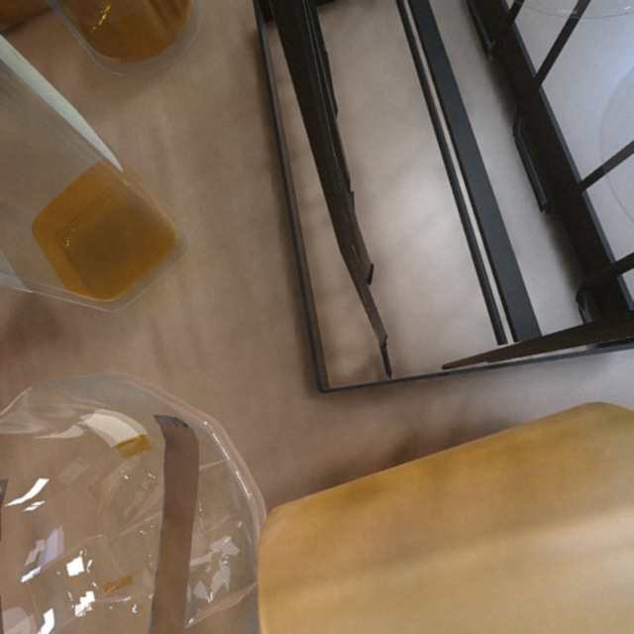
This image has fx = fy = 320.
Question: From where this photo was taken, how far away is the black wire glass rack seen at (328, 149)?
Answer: 3.8 centimetres

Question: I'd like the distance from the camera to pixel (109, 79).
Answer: 21.2 centimetres

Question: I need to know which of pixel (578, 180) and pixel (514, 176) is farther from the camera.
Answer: pixel (514, 176)

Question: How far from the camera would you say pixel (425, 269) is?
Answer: 15.4 centimetres

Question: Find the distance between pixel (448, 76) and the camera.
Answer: 9.9 centimetres

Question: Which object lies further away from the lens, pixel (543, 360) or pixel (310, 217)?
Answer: pixel (310, 217)

